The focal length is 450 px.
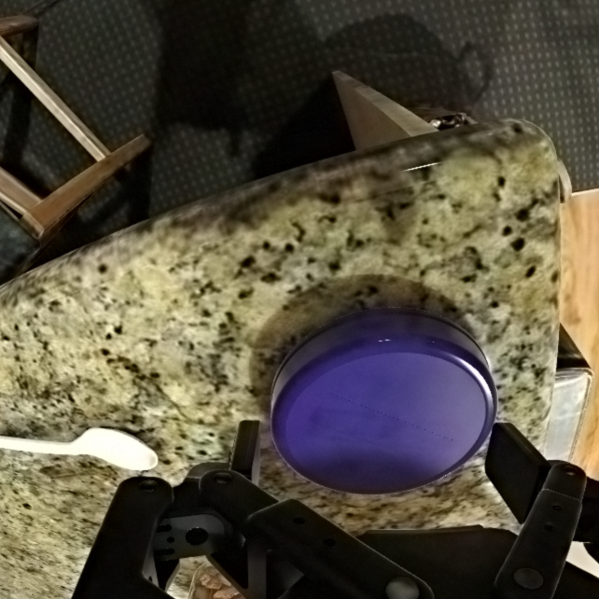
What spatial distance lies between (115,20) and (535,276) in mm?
1139

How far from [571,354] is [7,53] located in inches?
48.39

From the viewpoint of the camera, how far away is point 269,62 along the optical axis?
985 mm

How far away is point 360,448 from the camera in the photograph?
0.704 ft

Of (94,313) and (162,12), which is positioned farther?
(162,12)

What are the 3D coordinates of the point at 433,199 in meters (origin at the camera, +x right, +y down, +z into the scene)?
(0.052, -0.040, 0.170)

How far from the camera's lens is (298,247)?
18.2 cm

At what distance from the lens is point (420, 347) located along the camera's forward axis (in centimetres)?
18.1

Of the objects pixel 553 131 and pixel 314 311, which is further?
pixel 553 131

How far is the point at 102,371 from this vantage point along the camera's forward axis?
22.0 cm

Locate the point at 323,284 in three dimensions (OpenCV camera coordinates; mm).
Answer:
(10, -7, 191)

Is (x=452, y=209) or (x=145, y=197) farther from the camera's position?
(x=145, y=197)

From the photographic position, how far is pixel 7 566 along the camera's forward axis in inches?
15.61

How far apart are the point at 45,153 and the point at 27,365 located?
3.685 ft

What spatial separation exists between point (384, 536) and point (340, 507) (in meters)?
0.211

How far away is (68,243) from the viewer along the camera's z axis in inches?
48.54

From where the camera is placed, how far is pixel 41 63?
3.112 ft

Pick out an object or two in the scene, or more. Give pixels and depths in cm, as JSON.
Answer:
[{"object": "white spoon", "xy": [133, 449], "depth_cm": 24.5}]
